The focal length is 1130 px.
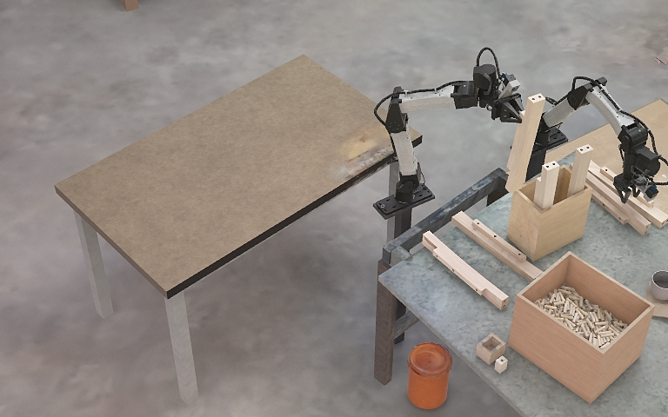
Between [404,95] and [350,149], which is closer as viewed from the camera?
[404,95]

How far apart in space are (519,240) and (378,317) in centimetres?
63.5

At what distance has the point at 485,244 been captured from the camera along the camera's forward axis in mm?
3786

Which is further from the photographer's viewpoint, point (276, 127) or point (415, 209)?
point (415, 209)

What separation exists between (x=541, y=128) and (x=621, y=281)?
674mm

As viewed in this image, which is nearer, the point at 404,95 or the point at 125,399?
the point at 404,95

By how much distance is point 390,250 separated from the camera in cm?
384.2

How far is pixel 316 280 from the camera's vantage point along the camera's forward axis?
15.522ft

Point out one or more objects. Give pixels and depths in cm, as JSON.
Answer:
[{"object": "orange bucket", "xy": [430, 389], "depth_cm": 416.6}, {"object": "wooden dowel box", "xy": [545, 339], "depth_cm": 334.2}, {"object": "small hollow wooden cube", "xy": [489, 345], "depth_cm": 348.6}]

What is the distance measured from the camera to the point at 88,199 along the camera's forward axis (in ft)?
13.32

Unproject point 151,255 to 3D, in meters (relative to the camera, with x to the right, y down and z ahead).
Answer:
(-0.624, 0.162, 3.859)

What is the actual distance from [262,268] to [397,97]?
137.7 cm

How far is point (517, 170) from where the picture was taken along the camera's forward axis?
356.2 cm

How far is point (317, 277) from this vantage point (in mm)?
4742

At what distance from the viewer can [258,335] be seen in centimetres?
451.6

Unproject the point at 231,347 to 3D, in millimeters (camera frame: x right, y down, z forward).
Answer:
(-406, 551, 4475)

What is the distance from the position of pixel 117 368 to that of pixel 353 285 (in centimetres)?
102.3

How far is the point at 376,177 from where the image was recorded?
17.016 feet
